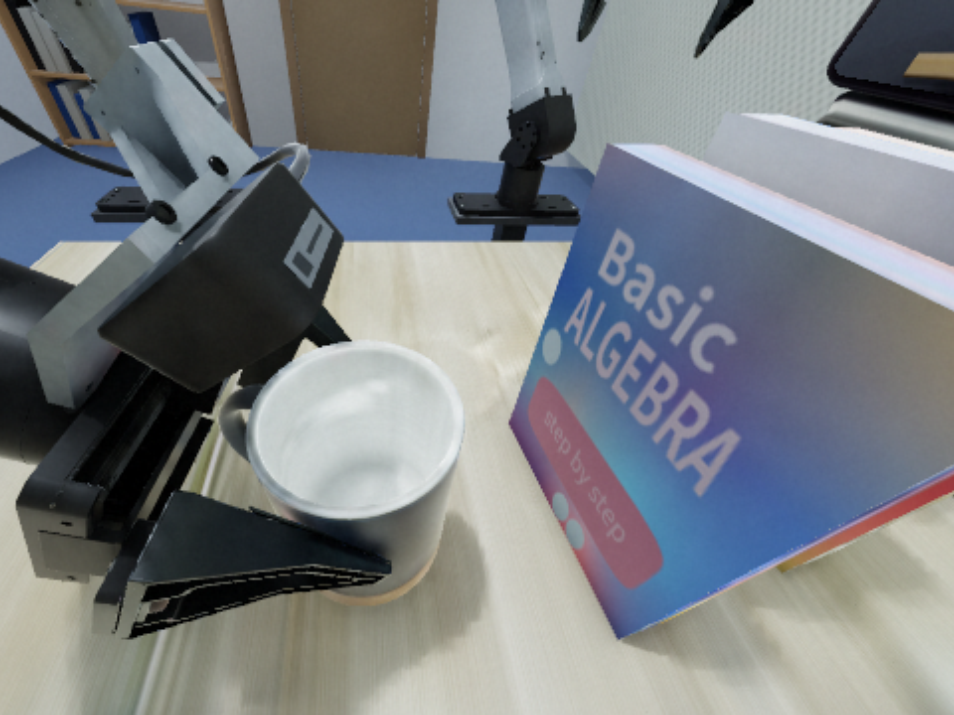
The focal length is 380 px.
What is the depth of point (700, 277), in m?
0.137
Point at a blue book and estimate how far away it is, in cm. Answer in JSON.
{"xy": [877, 374], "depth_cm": 9.5}
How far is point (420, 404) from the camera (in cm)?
18.0
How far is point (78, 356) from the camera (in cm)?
8.7
